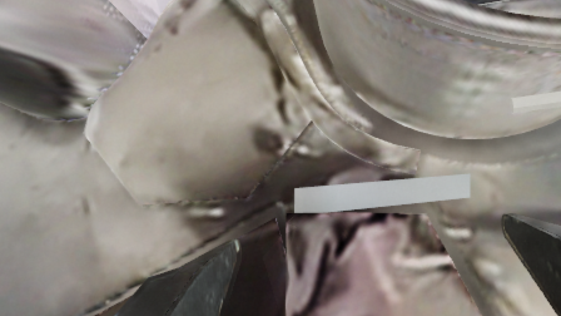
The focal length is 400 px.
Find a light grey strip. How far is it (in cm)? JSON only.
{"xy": [304, 197], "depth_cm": 18.1}
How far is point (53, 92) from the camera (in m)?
0.175
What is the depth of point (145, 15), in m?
0.190
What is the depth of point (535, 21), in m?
0.088
